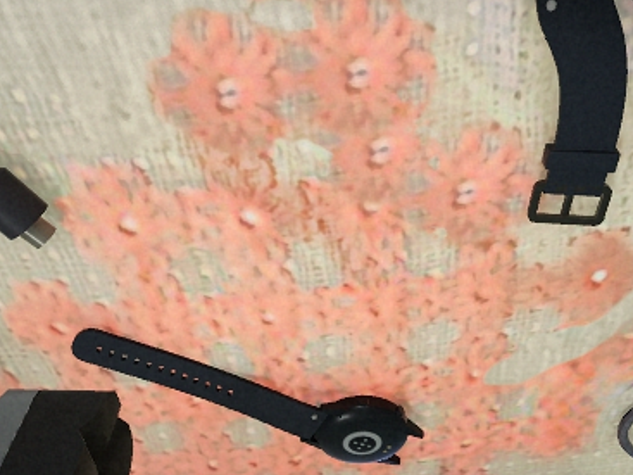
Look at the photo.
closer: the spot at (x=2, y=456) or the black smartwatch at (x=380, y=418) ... The spot at (x=2, y=456)
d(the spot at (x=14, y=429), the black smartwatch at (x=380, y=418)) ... 232 millimetres
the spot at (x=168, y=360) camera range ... 292 millimetres
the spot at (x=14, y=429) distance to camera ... 87 millimetres
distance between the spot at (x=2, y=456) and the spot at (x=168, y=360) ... 212 millimetres
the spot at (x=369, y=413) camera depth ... 299 millimetres
